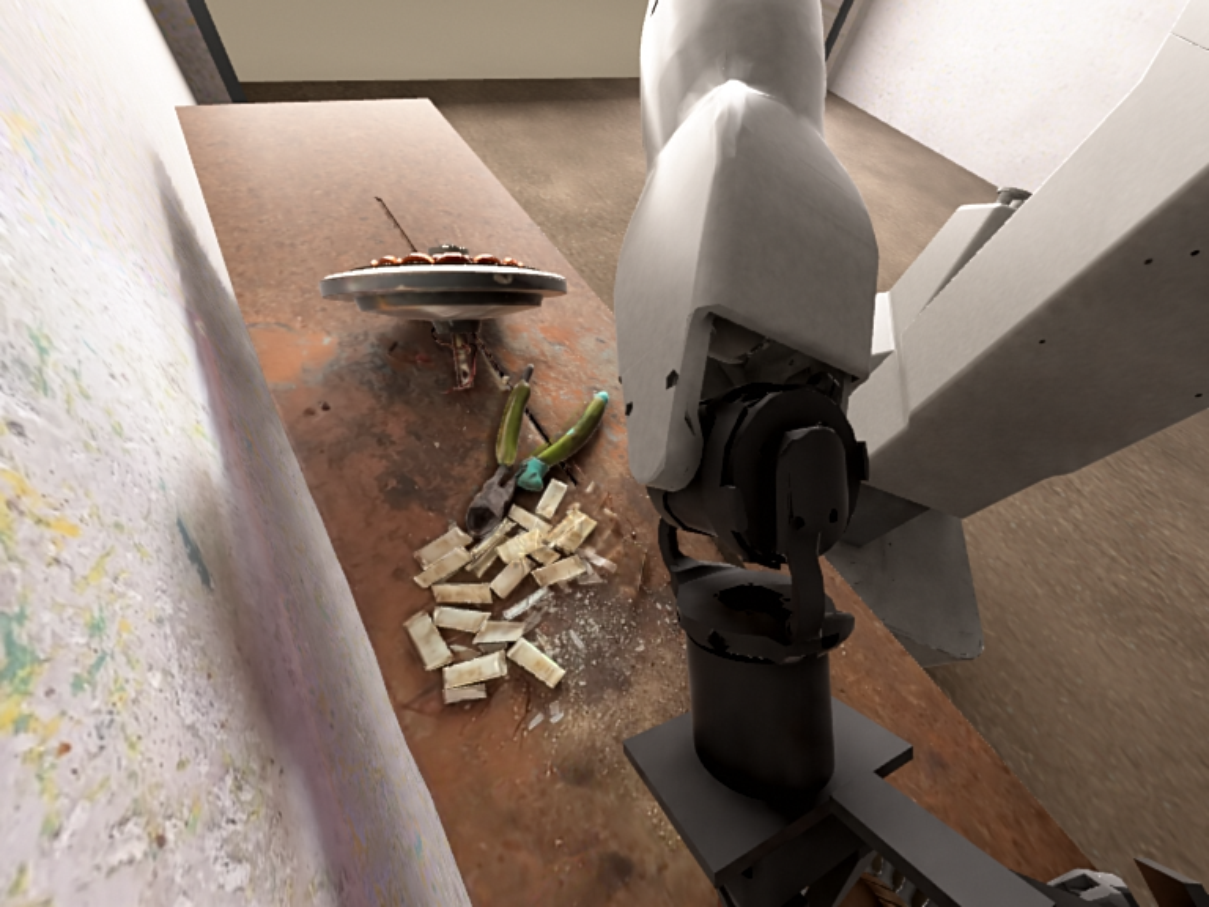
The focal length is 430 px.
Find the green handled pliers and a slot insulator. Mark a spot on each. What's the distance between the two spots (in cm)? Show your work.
Green handled pliers: at (479, 523), depth ≈ 34.8 cm
Slot insulator: at (466, 670), depth ≈ 29.0 cm
Gap across the image ≈ 9.0 cm
Depth gap = 34.8 − 29.0 = 5.8 cm
Total distance = √(gap across the image² + depth gap²) = √(9.0² + 5.8²) = 10.7 cm
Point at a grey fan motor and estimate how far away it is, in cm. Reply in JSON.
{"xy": [436, 292], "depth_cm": 31.8}
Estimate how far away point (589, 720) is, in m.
0.29
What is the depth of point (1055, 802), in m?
0.78
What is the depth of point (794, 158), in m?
0.17
